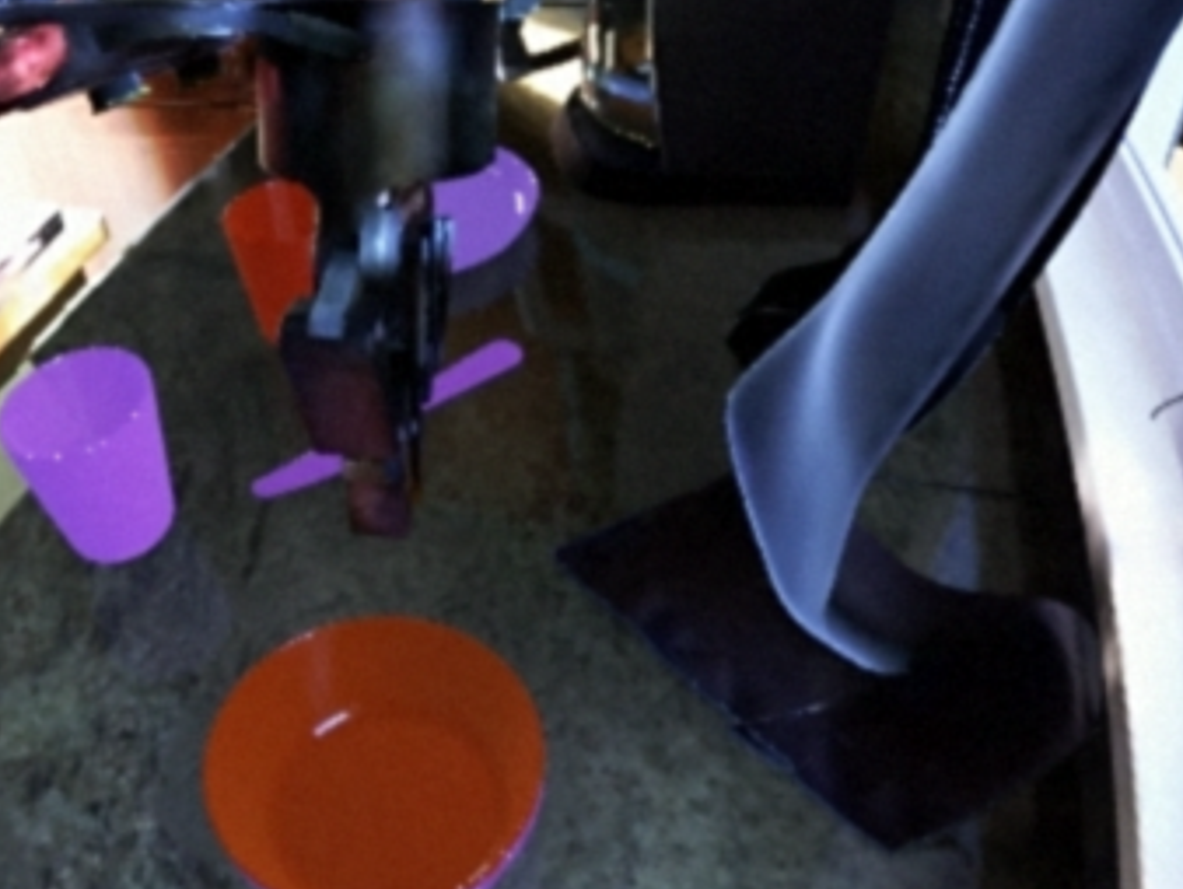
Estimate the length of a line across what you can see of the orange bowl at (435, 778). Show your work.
Actual span ≈ 11.7 cm
Opposite edges: (231, 696), (517, 839)
Span in the image = √((517 − 231)² + (839 − 696)²) = 320 px
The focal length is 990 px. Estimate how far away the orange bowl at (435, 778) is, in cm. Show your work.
Distance from the camera = focal length × actual span / span in the image = 990 × 11.7 / 320 = 36.2 cm
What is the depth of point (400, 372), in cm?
30.8
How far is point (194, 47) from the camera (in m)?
0.274
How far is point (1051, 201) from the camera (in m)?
0.216
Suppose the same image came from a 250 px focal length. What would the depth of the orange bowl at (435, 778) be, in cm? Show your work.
Distance from the camera = focal length × actual span / span in the image = 250 × 11.7 / 320 = 9.1 cm
